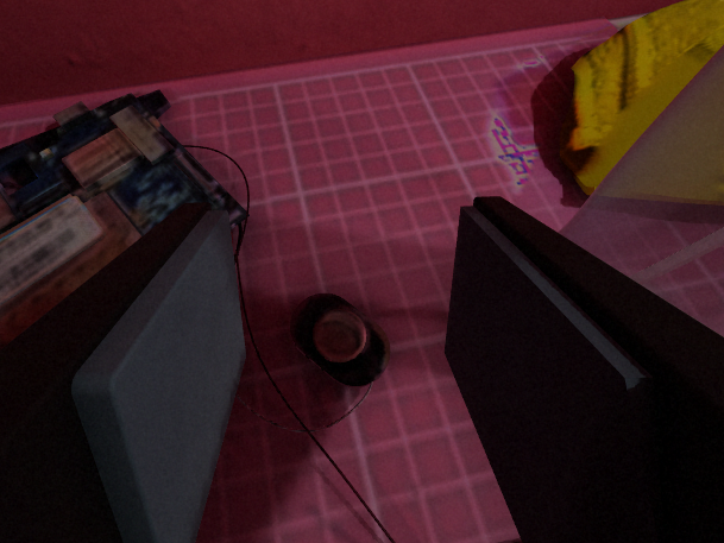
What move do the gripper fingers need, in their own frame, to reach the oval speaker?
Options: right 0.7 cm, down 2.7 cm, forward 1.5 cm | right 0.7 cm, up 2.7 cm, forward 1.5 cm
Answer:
right 0.7 cm, down 2.7 cm, forward 1.5 cm
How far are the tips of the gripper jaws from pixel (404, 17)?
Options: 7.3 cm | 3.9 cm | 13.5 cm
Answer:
13.5 cm
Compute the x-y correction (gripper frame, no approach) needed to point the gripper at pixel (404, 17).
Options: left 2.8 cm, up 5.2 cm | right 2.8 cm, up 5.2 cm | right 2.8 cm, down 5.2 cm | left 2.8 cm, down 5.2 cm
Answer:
right 2.8 cm, up 5.2 cm
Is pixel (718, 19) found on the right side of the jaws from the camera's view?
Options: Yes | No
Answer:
Yes
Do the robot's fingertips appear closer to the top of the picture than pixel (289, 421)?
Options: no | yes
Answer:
yes
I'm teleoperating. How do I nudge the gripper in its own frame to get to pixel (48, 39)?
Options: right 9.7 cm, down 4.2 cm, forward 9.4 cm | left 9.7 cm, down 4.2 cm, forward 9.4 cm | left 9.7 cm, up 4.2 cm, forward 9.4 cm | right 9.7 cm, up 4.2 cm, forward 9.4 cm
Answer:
left 9.7 cm, up 4.2 cm, forward 9.4 cm
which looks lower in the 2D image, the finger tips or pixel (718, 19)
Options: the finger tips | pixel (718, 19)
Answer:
the finger tips
